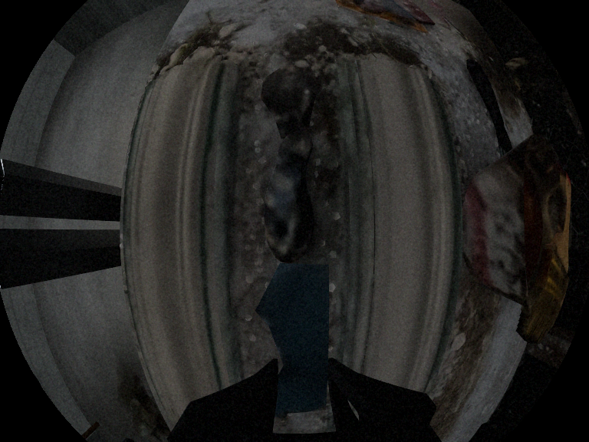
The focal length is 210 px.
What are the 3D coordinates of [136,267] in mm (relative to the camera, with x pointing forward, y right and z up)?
(148, -144, -42)

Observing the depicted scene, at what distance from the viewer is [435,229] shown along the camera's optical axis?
0.487 feet

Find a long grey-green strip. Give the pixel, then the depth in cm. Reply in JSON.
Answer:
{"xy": [226, 352], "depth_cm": 14.5}

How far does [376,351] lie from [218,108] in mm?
245

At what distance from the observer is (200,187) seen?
14.5 centimetres

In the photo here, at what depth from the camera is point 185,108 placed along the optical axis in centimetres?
15.1

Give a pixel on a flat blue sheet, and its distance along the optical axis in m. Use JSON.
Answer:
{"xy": [304, 308], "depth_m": 0.106}

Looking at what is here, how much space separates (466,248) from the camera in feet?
0.499

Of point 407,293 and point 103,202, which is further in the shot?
point 103,202

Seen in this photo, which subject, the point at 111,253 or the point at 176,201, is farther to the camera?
the point at 111,253

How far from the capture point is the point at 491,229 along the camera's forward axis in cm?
11.7

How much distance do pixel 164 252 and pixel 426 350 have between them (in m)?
0.251

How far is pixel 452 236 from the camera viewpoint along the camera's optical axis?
14.5 cm

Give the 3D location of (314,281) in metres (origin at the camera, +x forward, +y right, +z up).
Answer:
(0.106, 0.011, -0.032)

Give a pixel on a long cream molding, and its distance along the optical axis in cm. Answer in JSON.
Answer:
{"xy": [407, 248], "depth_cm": 14.6}

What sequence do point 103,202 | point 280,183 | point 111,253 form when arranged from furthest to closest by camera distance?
point 111,253
point 103,202
point 280,183

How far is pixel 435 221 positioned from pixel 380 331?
4.04 inches

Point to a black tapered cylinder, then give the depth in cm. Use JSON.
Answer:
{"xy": [501, 132], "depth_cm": 15.6}

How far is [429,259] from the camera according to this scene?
0.147m

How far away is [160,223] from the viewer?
5.75 inches

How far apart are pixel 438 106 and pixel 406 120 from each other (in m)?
0.050
